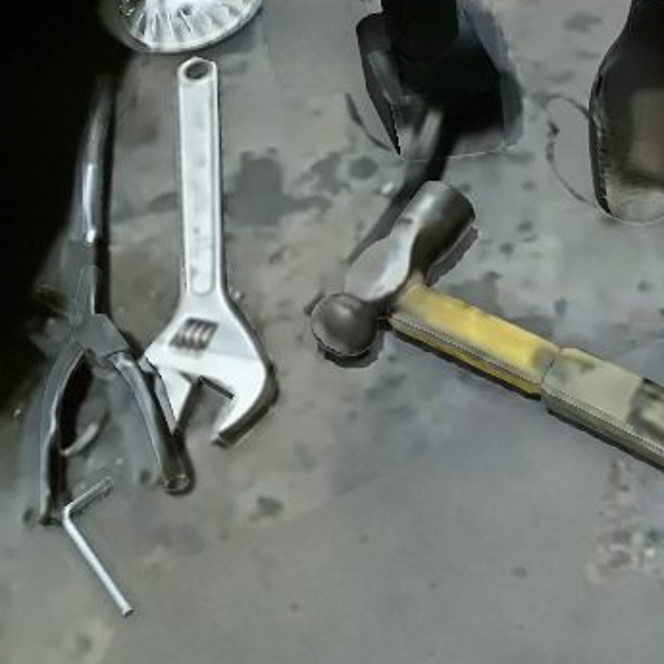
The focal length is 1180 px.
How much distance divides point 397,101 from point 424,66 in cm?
3.1

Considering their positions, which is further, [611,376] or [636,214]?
[636,214]

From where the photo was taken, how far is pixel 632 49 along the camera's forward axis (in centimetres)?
64.3

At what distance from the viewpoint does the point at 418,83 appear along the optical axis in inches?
29.51

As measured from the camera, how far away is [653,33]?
0.630 meters

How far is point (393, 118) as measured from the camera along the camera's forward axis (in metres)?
0.763

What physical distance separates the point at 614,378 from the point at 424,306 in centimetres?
11.5

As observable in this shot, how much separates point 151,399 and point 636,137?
0.322 metres

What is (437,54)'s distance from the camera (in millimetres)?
746

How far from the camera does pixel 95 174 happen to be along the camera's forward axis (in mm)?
813

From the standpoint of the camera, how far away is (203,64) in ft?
2.828

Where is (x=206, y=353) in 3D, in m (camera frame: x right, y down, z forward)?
(-0.077, 0.013, 0.722)

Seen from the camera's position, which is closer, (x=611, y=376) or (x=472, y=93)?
(x=611, y=376)

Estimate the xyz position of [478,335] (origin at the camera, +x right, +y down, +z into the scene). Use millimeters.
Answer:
(84, 2, 685)

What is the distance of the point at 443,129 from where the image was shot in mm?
769

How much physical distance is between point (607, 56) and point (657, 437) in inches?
8.35
